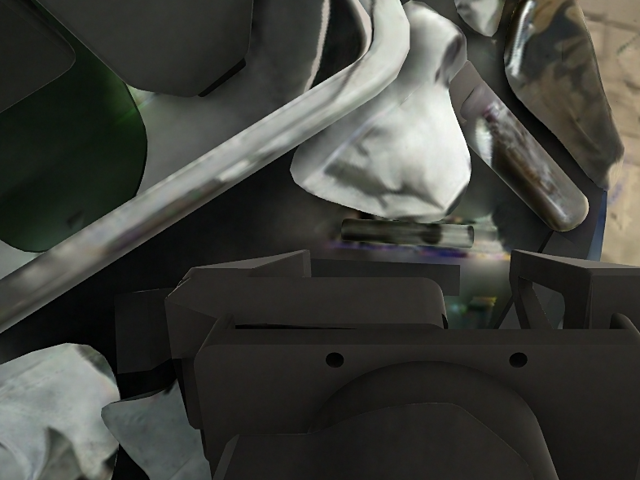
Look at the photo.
side-to-side offset of the camouflage rag located at 569,70 from fingertips
Report lengths in mm.
right 95 mm
Distance from the jaw tips to the camouflage rag located at 569,70 along the approach axis? Report lengths in mm.
about 110 mm
Would the hand remain short of the small grey cylinder located at 421,231 following a 20 mm forward move along its axis? True or false?
true
how far to strafe and how far to raise or lower to aim at pixel 21,137
Report lengths in mm.
left 206 mm / up 38 mm
Which direction and how far sideways to align the fingertips with the small grey cylinder located at 421,231? Report lengths in mm.
right 7 mm
Along the approach axis, how far is pixel 21,137 ahead of the jaws? Report lengths in mm.
about 74 mm
